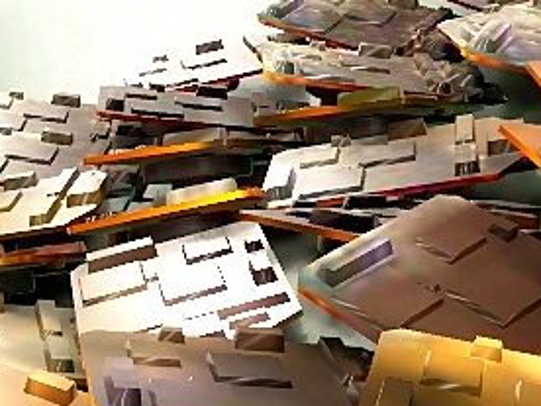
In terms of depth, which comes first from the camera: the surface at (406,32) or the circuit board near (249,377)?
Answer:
The circuit board near (249,377).
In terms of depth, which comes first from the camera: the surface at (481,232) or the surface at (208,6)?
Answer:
The surface at (481,232).
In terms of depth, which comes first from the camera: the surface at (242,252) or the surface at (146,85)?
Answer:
The surface at (242,252).
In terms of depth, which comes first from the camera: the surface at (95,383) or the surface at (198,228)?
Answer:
The surface at (95,383).
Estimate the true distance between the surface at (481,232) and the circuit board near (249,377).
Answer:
2.1 inches.
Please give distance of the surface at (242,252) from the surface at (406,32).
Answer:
6.5 inches.
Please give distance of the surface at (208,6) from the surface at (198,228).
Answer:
12.0 inches.
